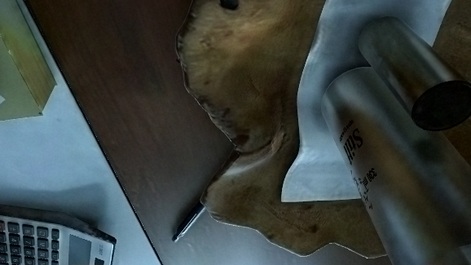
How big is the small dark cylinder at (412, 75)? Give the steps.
Physical size ≈ 8.0 cm
Endpoints: (363, 30), (462, 121)
Apparent size = √((462 - 363)² + (121 - 30)²) = 134 px
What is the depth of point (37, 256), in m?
0.398
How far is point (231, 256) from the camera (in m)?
0.427
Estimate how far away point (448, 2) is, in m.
0.244
